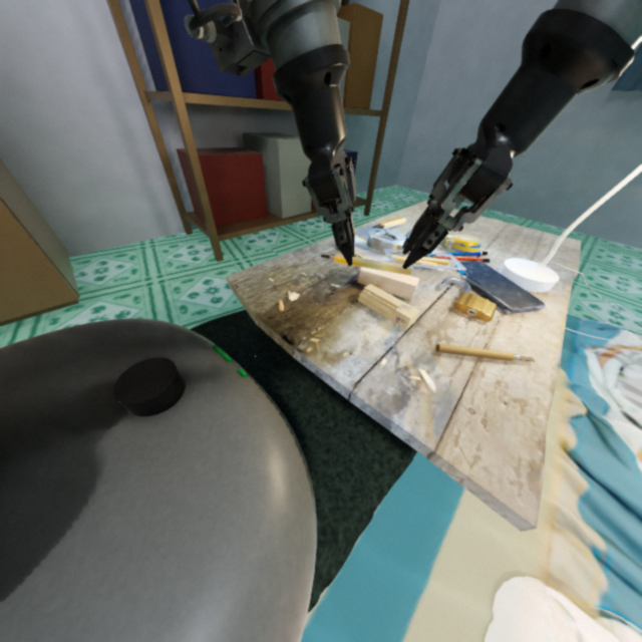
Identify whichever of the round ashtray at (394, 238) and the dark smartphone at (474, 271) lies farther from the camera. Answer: The round ashtray.
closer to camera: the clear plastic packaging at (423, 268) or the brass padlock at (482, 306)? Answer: The brass padlock.
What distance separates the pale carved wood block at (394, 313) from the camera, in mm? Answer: 374 millimetres.
